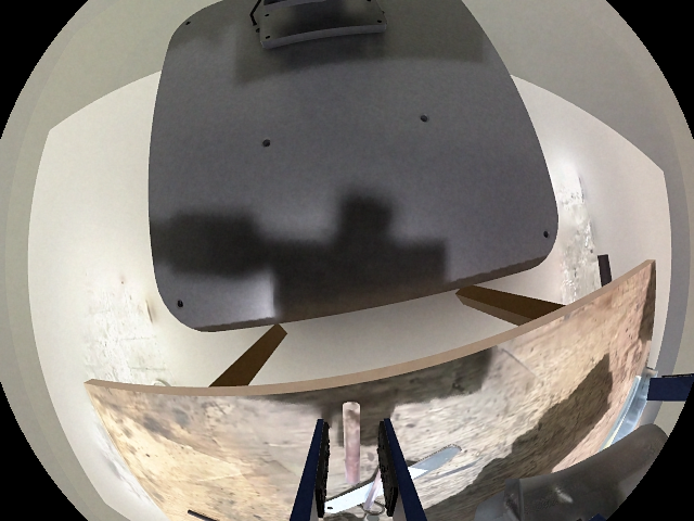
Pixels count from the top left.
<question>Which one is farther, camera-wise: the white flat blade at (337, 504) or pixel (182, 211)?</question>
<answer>Pixel (182, 211).</answer>
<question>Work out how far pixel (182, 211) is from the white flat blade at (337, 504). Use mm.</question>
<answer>327 mm.</answer>
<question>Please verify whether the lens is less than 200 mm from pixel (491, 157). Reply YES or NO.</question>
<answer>NO.</answer>
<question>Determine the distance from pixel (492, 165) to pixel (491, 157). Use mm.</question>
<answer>10 mm.</answer>
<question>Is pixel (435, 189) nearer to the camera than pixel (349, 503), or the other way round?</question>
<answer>Pixel (349, 503).</answer>
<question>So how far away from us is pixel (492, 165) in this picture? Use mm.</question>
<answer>245 mm.</answer>
